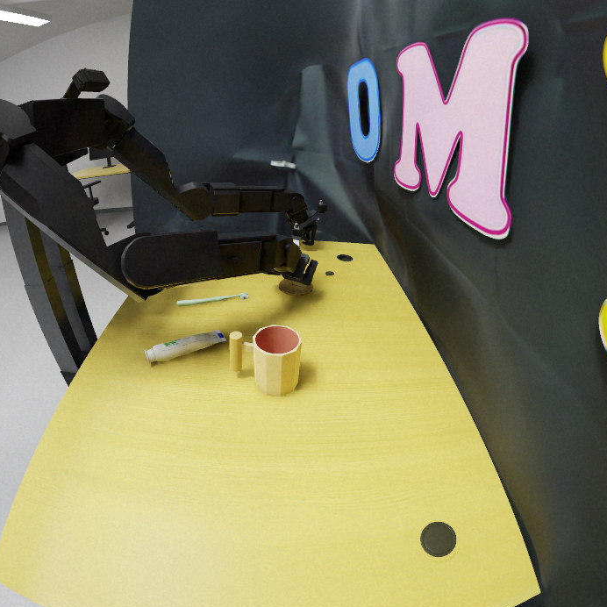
Q: Now determine: pixel (313,197) or the white toothpaste tube at (166,351), which is farther from the camera? Reply in plain English.
A: That would be pixel (313,197).
Q: Need depth of pixel (565,258) from the camera. (Unit: centimeters) No need to be exact. Reply in plain English.
A: 26 cm, roughly.
Q: What's the camera depth reading for the beige cup at (275,369), in centimeters? No need to be exact. Reply in plain English.
A: Around 51 cm.
Q: How far is pixel (395,166) from where the picture was taken, in centimeters? No need to be exact. Reply in plain English.
A: About 62 cm from the camera.
Q: Please determine how far apart the white toothpaste tube at (166,351) and the beige cup at (275,369) are. (Unit: centimeters) No need to be exact. Reply in plain English.
A: Estimated: 24 cm.
Q: Is it the case that pixel (253,157) lies farther from the camera than pixel (304,348)? Answer yes or no.
A: Yes
Q: From where this photo was taken, how far away is pixel (114,453), in centimeters? No need to be exact. Reply in plain English.
A: Estimated at 40 cm.
Q: What is the depth value of pixel (111,553), in centimeters? No need to be exact. Reply in plain English.
A: Its depth is about 27 cm.
